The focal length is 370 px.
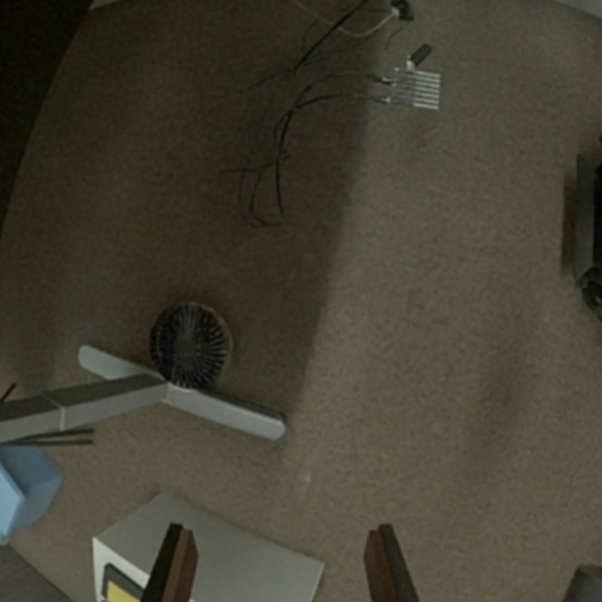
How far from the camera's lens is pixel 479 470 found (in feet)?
2.387

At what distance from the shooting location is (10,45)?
48.5 cm

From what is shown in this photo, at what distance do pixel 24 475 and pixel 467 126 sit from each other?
1.660 meters

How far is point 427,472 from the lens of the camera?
75.7 centimetres

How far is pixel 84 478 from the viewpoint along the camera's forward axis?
988mm

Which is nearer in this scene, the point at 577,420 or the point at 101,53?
the point at 577,420

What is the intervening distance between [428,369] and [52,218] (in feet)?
4.204

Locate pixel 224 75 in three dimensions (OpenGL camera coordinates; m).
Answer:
(-0.222, 0.671, -0.932)

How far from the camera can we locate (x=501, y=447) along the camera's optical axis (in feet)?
2.360

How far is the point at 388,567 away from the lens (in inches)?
3.06

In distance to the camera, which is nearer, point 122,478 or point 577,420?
point 577,420

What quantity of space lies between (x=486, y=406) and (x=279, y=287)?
558 millimetres

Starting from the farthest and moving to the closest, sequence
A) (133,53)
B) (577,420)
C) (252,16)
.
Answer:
(133,53) > (252,16) > (577,420)

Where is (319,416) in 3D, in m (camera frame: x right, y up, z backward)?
(0.045, -0.267, -0.823)

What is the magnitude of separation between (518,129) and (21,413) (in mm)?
1208

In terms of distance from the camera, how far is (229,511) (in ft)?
2.832

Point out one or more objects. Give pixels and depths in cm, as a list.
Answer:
- light blue box (5, 473): 79.4 cm
- round black grille (192, 361): 81.1 cm

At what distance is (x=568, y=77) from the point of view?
69.7 centimetres
